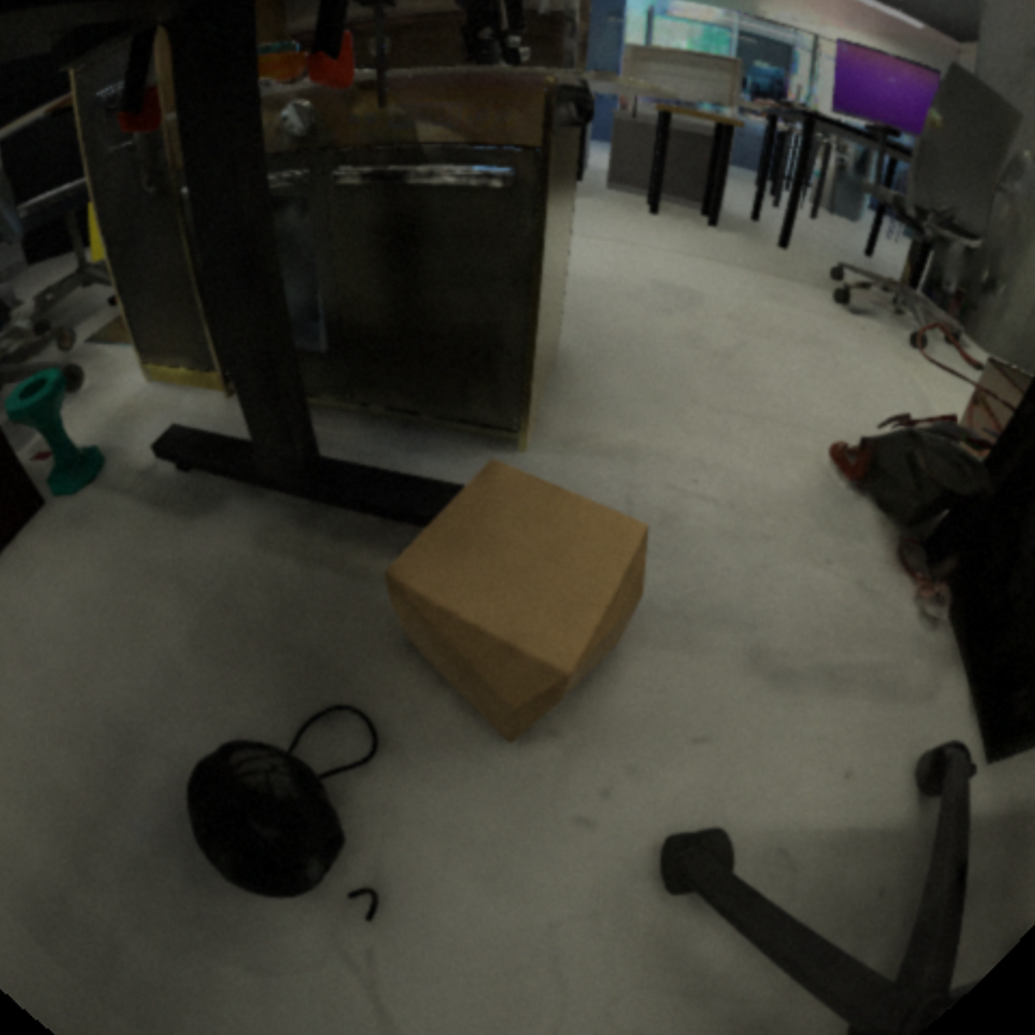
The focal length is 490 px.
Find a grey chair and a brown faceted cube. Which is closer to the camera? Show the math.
Grey chair: at (945, 188), depth ~ 101.3 cm
Brown faceted cube: at (523, 633), depth ~ 36.5 cm
Compare the depths: 36.5 < 101.3
Answer: brown faceted cube
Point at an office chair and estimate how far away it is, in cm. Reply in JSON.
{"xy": [762, 922], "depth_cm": 22.4}
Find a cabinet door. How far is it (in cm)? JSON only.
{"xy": [418, 259], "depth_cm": 63.8}
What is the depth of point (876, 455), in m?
0.740
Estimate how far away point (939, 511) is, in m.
0.632
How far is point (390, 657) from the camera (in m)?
0.528
